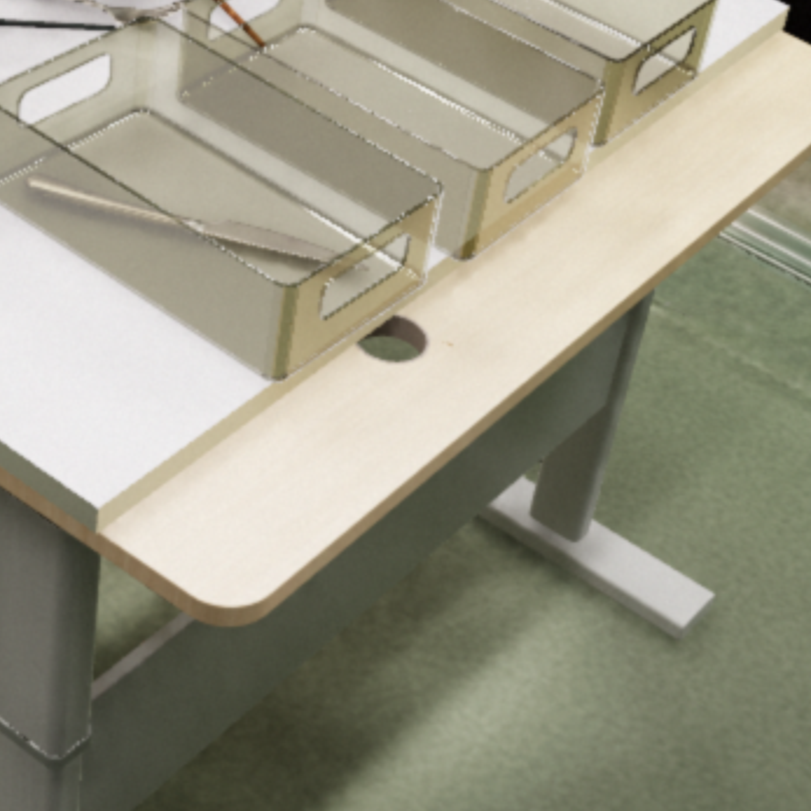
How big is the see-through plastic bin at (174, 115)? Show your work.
Physical size ≈ 28.5 cm
Edge pixels: (7, 79), (394, 305)
Apparent size = √((394 - 7)² + (305 - 79)²) = 448 px
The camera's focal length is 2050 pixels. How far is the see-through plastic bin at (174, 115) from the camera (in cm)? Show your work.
Distance = focal length · physical size / apparent size = 2050 · 28.5 / 448 = 130.4 cm
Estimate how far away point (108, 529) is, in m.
1.129
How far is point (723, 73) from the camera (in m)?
1.614
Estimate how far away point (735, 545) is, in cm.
209.7
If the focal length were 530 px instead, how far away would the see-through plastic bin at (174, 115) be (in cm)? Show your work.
Distance = focal length · physical size / apparent size = 530 · 28.5 / 448 = 33.7 cm
